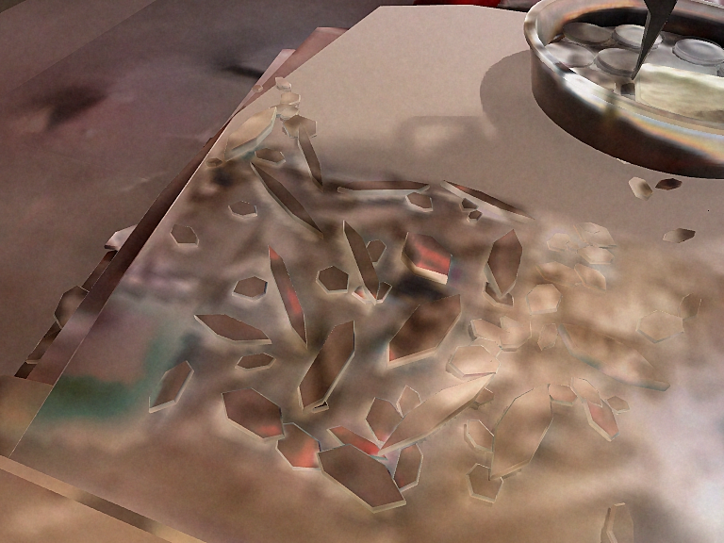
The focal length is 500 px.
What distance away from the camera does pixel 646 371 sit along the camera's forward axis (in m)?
0.14

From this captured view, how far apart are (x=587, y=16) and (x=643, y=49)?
0.316 feet

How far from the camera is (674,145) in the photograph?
0.662 feet

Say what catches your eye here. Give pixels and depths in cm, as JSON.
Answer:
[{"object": "coin", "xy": [590, 30], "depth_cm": 26.9}, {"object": "brown elongated flake", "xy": [325, 373], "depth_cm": 13.9}, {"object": "flakes", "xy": [519, 418], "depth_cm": 13.4}]

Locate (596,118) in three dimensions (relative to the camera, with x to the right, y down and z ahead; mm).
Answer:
(100, -65, 213)

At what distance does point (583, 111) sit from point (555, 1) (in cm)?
9.0

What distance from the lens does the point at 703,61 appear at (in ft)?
0.83

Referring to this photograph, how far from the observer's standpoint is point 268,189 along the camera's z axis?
0.19m

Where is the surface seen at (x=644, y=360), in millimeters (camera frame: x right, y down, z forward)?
(83, 26, 148)

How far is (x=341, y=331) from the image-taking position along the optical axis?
5.85 inches

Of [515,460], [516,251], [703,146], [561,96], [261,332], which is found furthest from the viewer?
[561,96]

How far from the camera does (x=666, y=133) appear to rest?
19.8 centimetres

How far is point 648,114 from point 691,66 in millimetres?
93

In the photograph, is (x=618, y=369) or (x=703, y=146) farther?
(x=703, y=146)

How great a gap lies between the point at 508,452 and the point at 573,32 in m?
0.23

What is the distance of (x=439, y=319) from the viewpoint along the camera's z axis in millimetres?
154

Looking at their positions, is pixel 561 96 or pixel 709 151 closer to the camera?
pixel 709 151

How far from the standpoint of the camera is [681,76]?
223 millimetres
